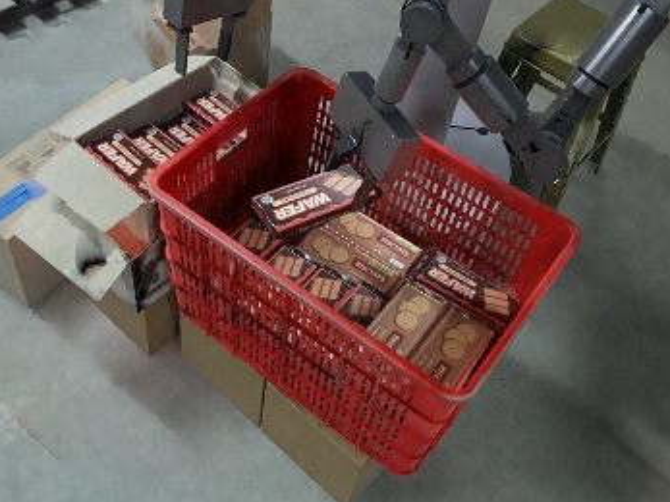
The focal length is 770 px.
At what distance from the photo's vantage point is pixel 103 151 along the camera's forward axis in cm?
146.5

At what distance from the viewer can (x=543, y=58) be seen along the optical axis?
183.6 cm

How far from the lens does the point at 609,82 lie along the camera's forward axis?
1.14 meters

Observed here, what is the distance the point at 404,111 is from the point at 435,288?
41.5cm

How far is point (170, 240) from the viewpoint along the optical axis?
4.382 ft

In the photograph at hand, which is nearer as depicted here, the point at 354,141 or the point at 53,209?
the point at 354,141

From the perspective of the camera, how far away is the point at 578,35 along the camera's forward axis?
187.6 cm

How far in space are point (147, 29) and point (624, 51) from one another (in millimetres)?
1579

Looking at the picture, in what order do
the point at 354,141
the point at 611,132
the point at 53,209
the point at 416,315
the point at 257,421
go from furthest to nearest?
the point at 611,132 → the point at 257,421 → the point at 53,209 → the point at 416,315 → the point at 354,141

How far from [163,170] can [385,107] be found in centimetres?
38.8

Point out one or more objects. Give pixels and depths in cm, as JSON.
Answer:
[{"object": "wafer pack", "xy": [313, 195], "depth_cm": 123.0}, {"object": "red plastic crate", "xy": [263, 163], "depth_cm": 152.5}, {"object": "open cardboard box", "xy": [151, 99], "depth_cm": 154.3}]

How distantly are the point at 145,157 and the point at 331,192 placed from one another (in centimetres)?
43.6

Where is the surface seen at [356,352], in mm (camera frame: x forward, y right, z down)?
(1175, 32, 155)

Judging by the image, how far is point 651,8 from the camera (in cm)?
109.1

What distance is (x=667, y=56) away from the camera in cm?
267.8

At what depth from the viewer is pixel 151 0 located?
215.8 cm

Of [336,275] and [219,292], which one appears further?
[336,275]

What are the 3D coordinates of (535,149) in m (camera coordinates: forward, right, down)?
(1.176, 0.310, -0.156)
